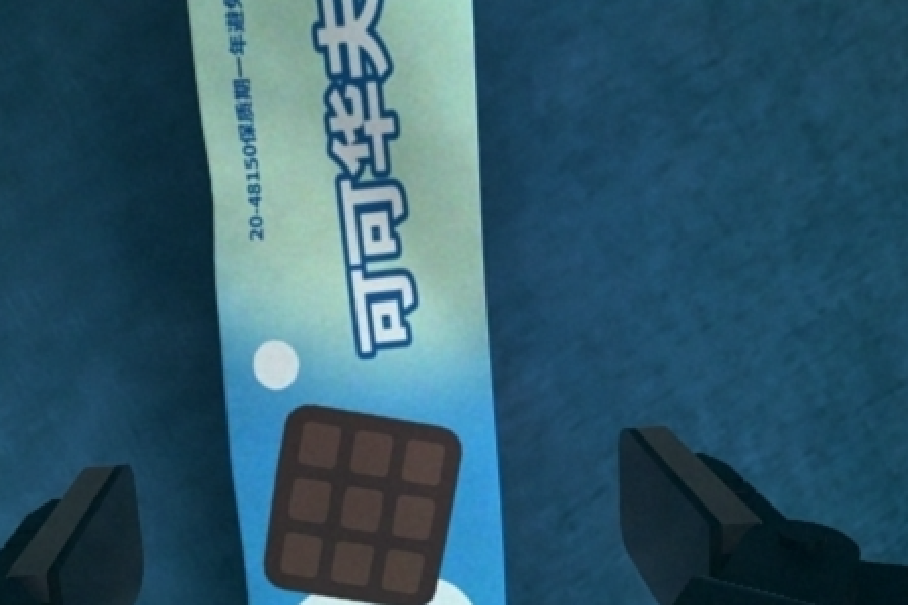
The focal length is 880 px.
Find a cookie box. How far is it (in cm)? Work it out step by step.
Pixel: (299, 143)
Edges: (215, 282), (485, 265)
Apparent size = sqrt((485 - 215)**2 + (282 - 265)**2) = 271 px
True size ~ 5.3 cm
Depth = focal length * true size / apparent size = 880 * 5.3 / 271 = 17.2 cm
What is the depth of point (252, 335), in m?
0.175
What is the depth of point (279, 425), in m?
0.178
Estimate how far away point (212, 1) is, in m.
0.163
